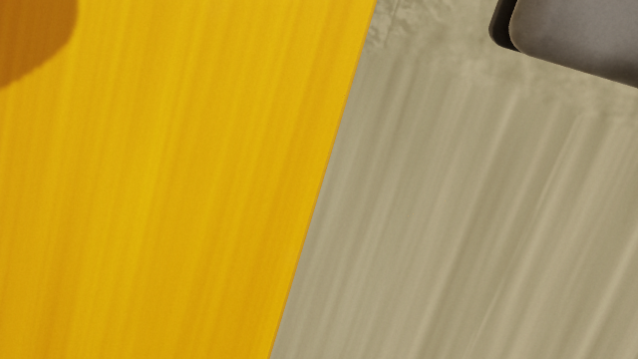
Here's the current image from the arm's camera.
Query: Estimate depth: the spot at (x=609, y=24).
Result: Close to 1041 mm.
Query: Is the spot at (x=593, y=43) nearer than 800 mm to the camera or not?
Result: No
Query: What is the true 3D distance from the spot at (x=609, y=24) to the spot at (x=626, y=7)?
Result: 30 mm or so.
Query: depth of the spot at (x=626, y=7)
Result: About 1033 mm from the camera.
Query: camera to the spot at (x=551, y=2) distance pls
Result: The camera is 1033 mm from the spot at (x=551, y=2).
